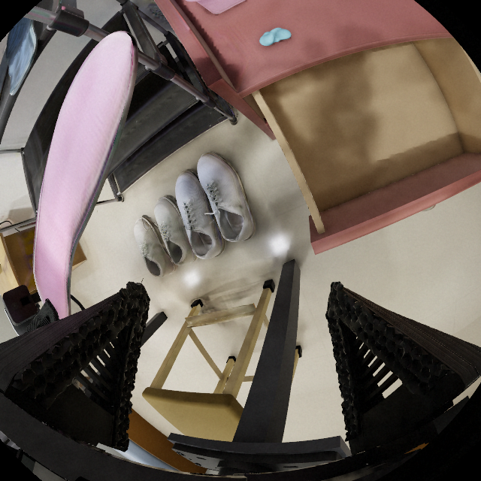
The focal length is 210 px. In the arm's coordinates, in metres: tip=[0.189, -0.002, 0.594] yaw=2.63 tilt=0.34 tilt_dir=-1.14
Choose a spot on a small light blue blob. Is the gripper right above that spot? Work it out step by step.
Small light blue blob: pixel (267, 39)
Going straight down, the gripper lands at: (290, 195)
Error right in the picture ≈ -0.006 m
Error up in the picture ≈ 0.218 m
Picture right, in the arm's axes = (cos(yaw), sin(yaw)) = (cos(2.63), sin(2.63)) = (-0.872, 0.490)
Picture up, in the arm's axes = (-sin(yaw), cos(yaw)) = (-0.490, -0.872)
Move = error right · picture right + error up · picture up = -0.006 · (-0.872, 0.490) + 0.218 · (-0.490, -0.872) = (-0.102, -0.193) m
Target = tip + move = (0.189, -0.002) + (-0.102, -0.193) = (0.087, -0.195) m
Length of the move = √((-0.102)² + (-0.193)²) = 0.218 m
Lined up (within 0.02 m)? 0.218 ≥ 0.02, so no
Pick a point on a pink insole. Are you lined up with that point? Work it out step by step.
Pink insole: pixel (90, 108)
Going straight down, the gripper lands at: (290, 195)
Error right in the picture ≈ -0.081 m
Error up in the picture ≈ 0.098 m
Picture right, in the arm's axes = (cos(yaw), sin(yaw)) = (cos(2.63), sin(2.63)) = (-0.872, 0.490)
Picture up, in the arm's axes = (-sin(yaw), cos(yaw)) = (-0.490, -0.872)
Move = error right · picture right + error up · picture up = -0.081 · (-0.872, 0.490) + 0.098 · (-0.490, -0.872) = (0.023, -0.125) m
Target = tip + move = (0.189, -0.002) + (0.023, -0.125) = (0.212, -0.127) m
Length of the move = √(0.023² + (-0.125)²) = 0.127 m
Lined up (within 0.02 m)? 0.127 ≥ 0.02, so no
